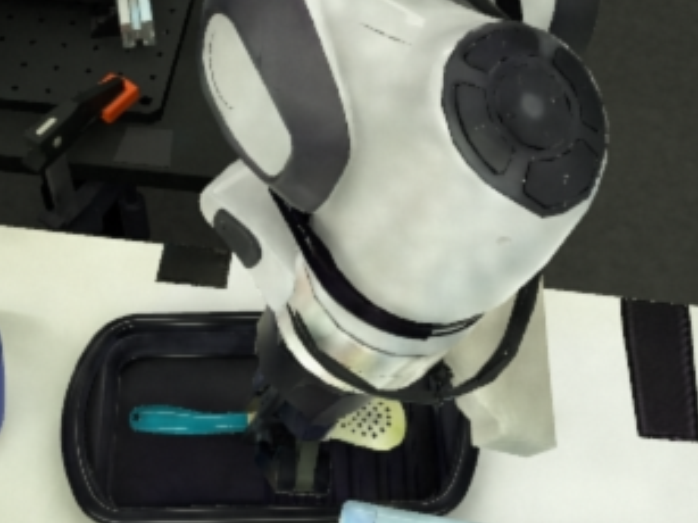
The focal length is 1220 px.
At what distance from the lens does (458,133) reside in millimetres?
411

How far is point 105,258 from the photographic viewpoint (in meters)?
0.862

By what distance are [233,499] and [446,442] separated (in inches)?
5.38

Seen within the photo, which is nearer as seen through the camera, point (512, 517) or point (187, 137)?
point (512, 517)

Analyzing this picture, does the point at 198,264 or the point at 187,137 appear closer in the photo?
the point at 198,264

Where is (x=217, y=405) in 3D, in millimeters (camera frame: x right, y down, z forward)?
(-86, 94, 787)

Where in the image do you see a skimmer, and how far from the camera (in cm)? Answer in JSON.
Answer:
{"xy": [146, 421], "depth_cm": 70.8}

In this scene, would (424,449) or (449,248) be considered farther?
(424,449)

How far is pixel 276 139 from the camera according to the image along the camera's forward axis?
470mm

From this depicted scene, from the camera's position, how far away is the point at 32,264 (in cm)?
85.6

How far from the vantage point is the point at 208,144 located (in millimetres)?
914

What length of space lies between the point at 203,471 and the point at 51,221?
0.864 ft

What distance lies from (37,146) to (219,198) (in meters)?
0.350

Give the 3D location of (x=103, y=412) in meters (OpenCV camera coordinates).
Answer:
(-0.154, 0.095, 0.761)

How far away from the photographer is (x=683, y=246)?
1.894 meters

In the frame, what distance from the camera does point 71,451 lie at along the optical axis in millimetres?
733

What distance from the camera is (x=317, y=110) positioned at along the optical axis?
0.453m

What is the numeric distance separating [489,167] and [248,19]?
0.115m
